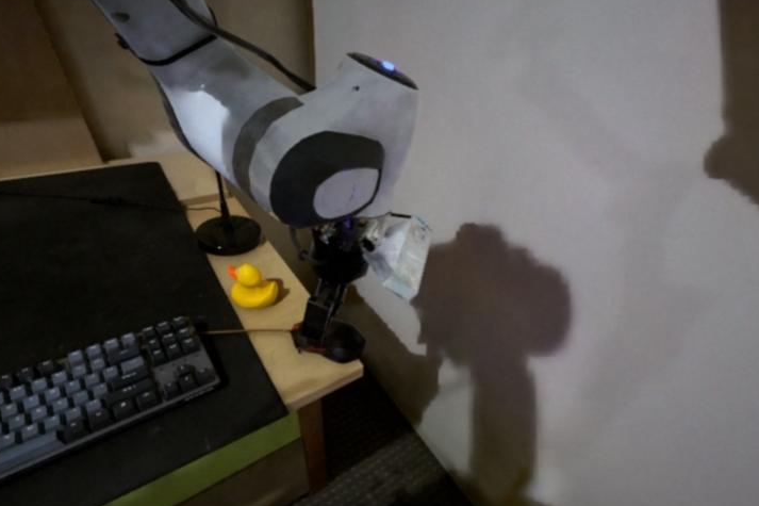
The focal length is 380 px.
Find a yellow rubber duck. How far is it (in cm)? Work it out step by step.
Location: (250, 279)
Edges: (232, 288), (276, 283)
Apparent size = sqrt((276 - 232)**2 + (288 - 283)**2) = 44 px
Physical size ~ 7.3 cm
Depth = focal length * physical size / apparent size = 380 * 7.3 / 44 = 63.0 cm
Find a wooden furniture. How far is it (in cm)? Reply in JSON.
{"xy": [227, 504], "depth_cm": 87.3}
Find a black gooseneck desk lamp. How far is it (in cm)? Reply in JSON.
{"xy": [211, 232], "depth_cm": 73.7}
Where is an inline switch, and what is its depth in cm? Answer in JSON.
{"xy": [100, 198], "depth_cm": 76.2}
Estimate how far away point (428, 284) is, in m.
0.96
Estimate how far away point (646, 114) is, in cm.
46.3
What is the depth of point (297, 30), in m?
1.01
